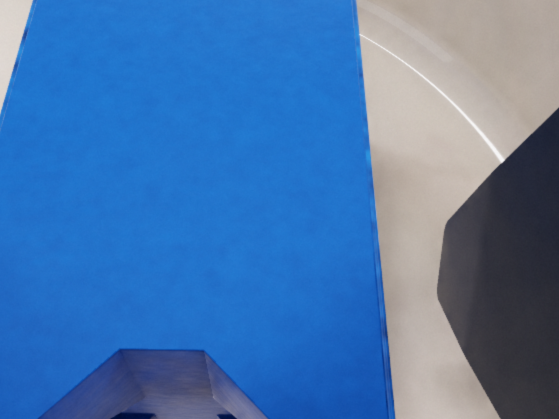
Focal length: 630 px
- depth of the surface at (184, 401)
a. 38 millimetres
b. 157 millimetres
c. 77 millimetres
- c.
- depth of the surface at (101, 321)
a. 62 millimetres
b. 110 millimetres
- a.
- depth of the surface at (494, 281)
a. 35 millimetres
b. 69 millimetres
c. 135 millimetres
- b.
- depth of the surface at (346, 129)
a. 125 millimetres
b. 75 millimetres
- b.
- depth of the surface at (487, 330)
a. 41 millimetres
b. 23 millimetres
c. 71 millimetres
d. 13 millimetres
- c.
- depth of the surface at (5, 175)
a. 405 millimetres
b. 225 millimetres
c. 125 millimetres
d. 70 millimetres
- d.
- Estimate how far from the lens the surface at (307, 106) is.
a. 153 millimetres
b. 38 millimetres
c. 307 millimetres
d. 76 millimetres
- d.
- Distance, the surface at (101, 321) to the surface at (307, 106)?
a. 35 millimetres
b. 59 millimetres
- a.
